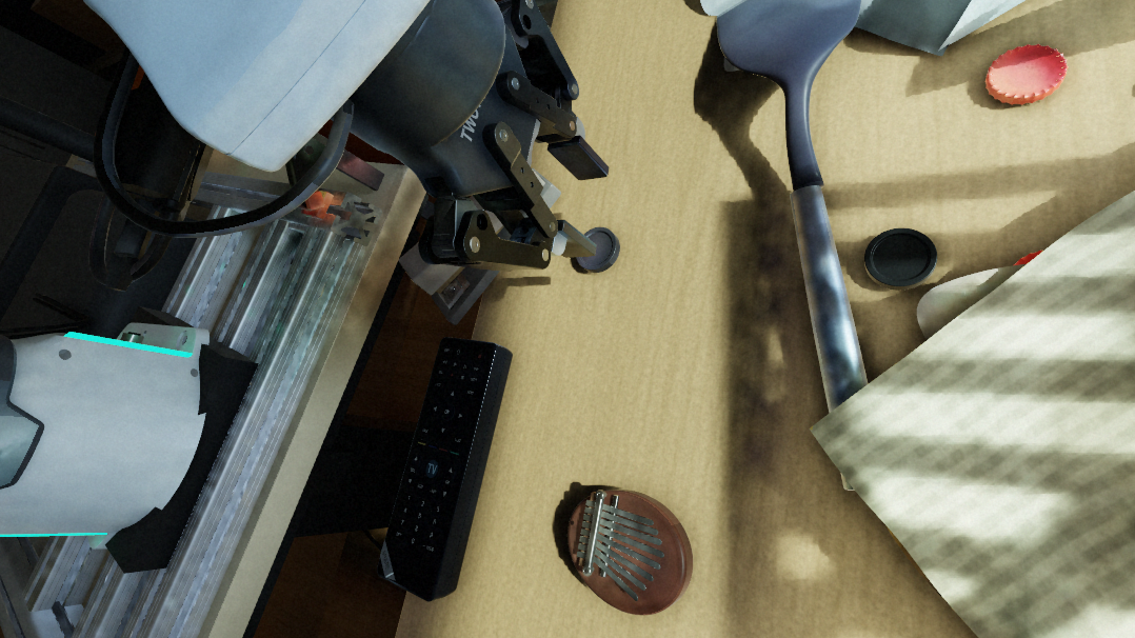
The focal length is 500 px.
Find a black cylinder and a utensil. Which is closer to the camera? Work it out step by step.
Black cylinder: pixel (910, 267), depth ≈ 25.1 cm
Utensil: pixel (805, 35), depth ≈ 28.8 cm
Comparison: 25.1 < 28.8
Closer: black cylinder
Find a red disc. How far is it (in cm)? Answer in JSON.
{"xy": [1020, 83], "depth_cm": 25.3}
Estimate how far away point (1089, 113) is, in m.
0.241
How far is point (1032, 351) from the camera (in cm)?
19.7
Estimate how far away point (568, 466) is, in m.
0.311
